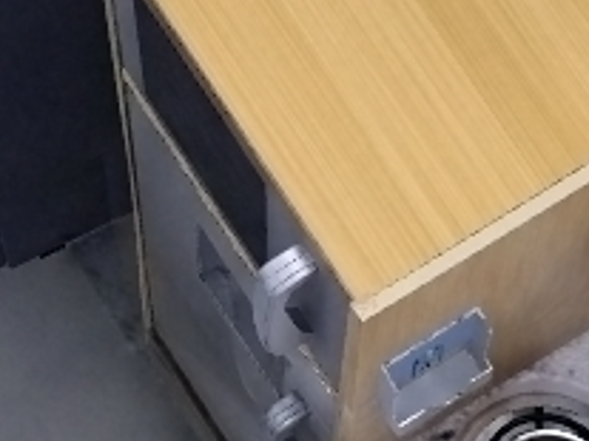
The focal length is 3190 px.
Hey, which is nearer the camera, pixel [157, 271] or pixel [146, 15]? Pixel [146, 15].
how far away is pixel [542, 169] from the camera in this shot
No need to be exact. Around 1.8 metres.
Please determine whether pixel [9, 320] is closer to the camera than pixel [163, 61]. No.
